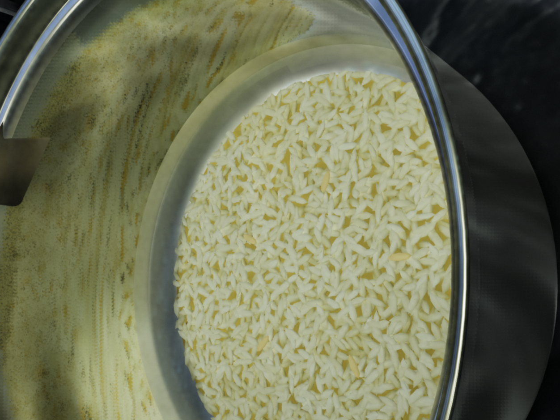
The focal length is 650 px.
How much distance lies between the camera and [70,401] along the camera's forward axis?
0.218m

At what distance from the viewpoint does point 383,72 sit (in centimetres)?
21.2

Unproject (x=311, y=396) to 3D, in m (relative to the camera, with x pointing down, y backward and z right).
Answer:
(0.061, -0.214, 0.010)

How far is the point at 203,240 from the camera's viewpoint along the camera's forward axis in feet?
0.841

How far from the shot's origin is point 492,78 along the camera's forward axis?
20.2 cm

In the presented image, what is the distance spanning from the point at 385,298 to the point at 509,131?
6.4 cm

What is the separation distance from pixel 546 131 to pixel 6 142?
0.545 feet

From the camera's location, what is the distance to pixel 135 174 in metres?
0.248

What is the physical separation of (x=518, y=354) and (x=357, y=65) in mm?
114

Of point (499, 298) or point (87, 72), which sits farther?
point (87, 72)

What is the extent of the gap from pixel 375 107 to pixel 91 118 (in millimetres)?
96

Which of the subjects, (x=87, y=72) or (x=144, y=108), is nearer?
(x=87, y=72)

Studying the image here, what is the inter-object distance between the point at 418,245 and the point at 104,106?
11.5cm

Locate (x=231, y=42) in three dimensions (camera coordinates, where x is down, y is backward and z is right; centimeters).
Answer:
(-5.6, -21.7, -1.6)

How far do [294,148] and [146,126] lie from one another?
0.182 ft

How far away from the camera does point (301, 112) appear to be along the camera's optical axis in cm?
23.0

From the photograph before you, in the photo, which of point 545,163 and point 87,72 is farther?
point 87,72

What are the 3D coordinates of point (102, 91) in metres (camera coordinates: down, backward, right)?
(-0.040, -0.218, -0.059)

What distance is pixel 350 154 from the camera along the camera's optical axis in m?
0.217

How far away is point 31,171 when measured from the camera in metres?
0.217

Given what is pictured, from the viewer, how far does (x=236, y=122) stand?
250mm

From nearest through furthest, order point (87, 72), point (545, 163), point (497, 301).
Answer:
point (497, 301), point (545, 163), point (87, 72)

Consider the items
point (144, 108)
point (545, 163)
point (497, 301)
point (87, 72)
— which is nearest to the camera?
point (497, 301)
